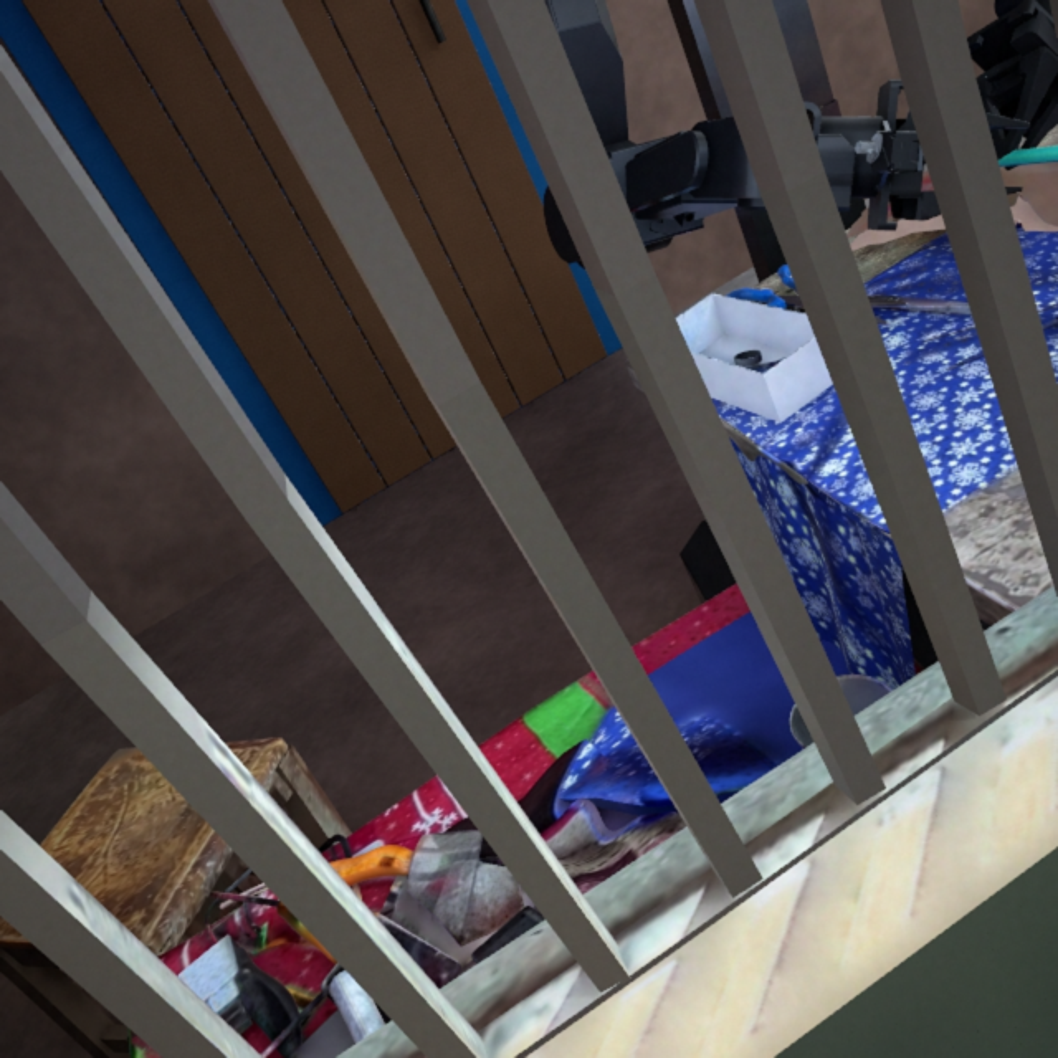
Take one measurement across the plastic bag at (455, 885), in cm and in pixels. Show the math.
Actual size: about 6.2 cm
Opposite edges: (425, 909), (487, 862)
Size in the image = sqrt((487 - 425)^2 + (909 - 862)^2) = 78 px
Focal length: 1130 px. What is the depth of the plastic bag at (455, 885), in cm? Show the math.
Distance from the camera = focal length * actual size / size in the image = 1130 * 6.2 / 78 = 89.8 cm
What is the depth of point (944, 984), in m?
0.52
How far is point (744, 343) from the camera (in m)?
1.11
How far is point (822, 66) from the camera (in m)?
1.33
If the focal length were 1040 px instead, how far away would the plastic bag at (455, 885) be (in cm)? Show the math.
Distance from the camera = focal length * actual size / size in the image = 1040 * 6.2 / 78 = 82.7 cm
